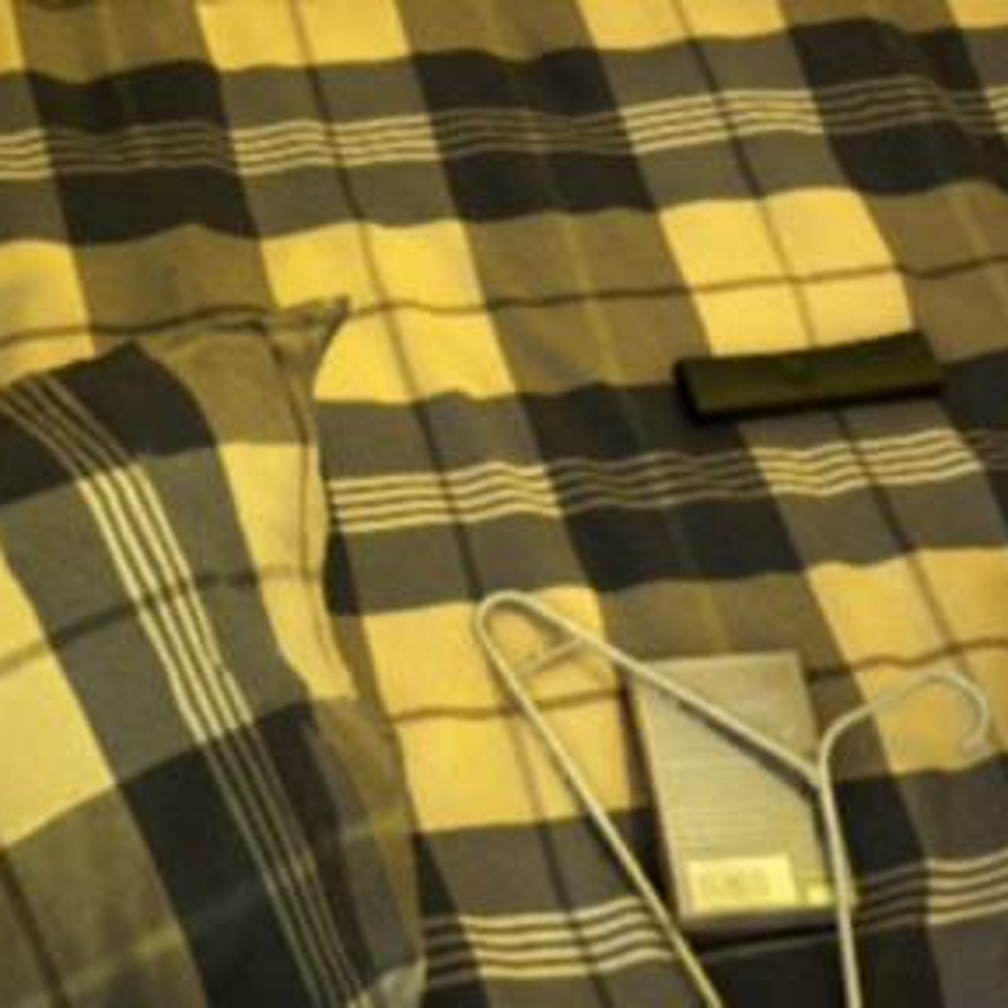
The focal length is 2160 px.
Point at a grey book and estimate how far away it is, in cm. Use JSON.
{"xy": [726, 855], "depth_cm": 128.7}
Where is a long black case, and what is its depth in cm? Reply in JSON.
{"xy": [768, 390], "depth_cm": 149.8}
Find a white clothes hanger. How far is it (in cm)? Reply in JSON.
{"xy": [971, 743], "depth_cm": 128.2}
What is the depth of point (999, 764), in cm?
134.1
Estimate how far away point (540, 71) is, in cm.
164.9
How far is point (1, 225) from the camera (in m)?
1.468
